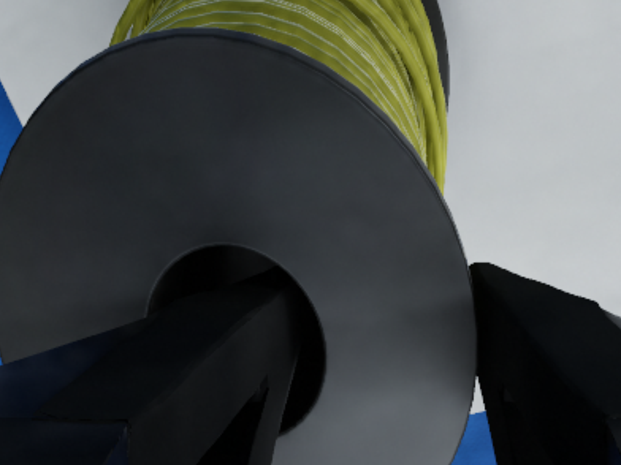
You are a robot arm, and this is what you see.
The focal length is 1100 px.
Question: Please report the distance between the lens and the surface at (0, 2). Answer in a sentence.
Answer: The estimated depth of the surface at (0, 2) from the camera is 24.4 cm.

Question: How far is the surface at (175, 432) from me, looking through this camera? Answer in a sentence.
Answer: The photo places the surface at (175, 432) at a depth of 10.4 cm.

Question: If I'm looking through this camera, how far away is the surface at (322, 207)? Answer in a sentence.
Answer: The surface at (322, 207) appears at a camera distance of 13.9 cm.

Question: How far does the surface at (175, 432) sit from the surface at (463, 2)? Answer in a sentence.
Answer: Taking depth into account, the surface at (463, 2) and the surface at (175, 432) are 15.9 cm apart.

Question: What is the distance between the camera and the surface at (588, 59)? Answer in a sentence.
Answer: The photo places the surface at (588, 59) at a depth of 24.5 cm.

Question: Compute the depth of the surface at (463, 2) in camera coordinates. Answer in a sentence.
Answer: The camera sees the surface at (463, 2) at a depth of 24.0 cm.

